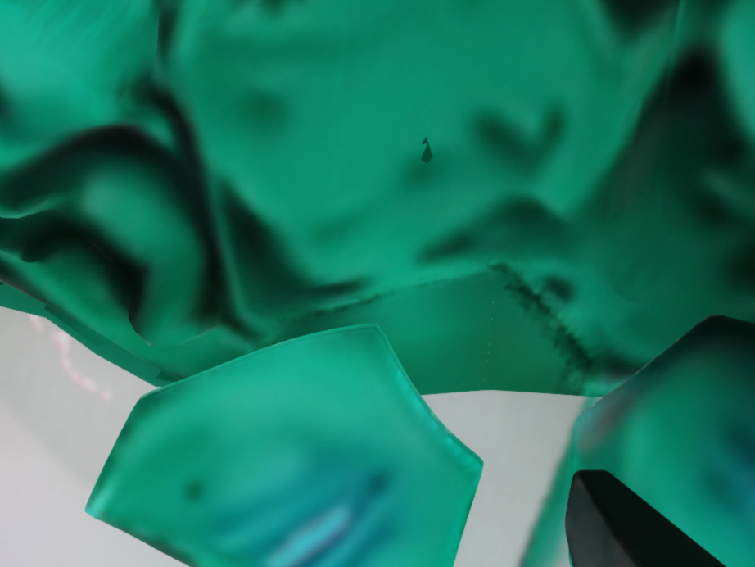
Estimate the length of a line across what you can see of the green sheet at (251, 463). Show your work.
Real size ≈ 6.3 cm
Endpoints: (104, 463), (483, 463)
Size in pixels = 483 - 104 = 379 px
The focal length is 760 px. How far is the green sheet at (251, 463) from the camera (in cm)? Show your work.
Distance from the camera = focal length * real size / size in pixels = 760 * 6.3 / 379 = 12.6 cm
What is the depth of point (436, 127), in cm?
13.5
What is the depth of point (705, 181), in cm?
14.6
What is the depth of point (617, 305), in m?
0.148
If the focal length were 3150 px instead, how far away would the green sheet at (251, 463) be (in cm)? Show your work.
Distance from the camera = focal length * real size / size in pixels = 3150 * 6.3 / 379 = 52.4 cm
